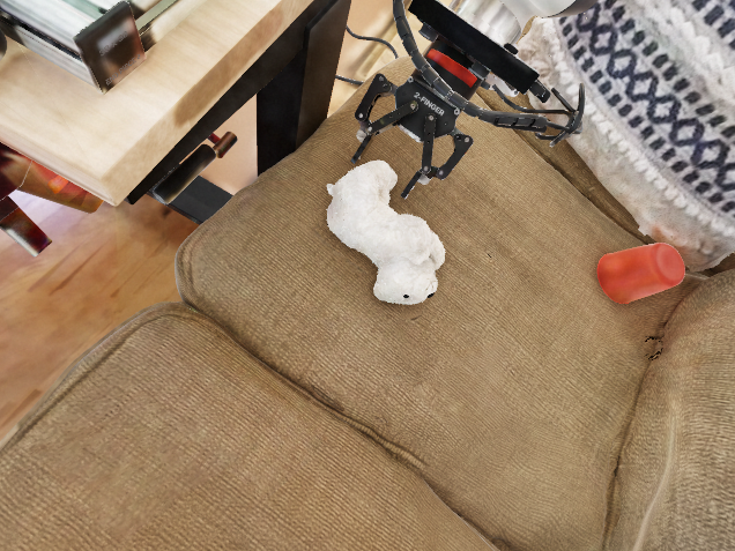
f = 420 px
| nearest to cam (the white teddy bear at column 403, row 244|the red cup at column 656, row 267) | The white teddy bear. |
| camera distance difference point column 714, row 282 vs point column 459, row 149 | 9.2 centimeters. |
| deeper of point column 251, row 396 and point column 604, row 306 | Point column 604, row 306. |
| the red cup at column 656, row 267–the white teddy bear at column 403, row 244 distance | 34.5 centimeters. |
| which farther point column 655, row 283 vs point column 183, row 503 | Point column 655, row 283. |
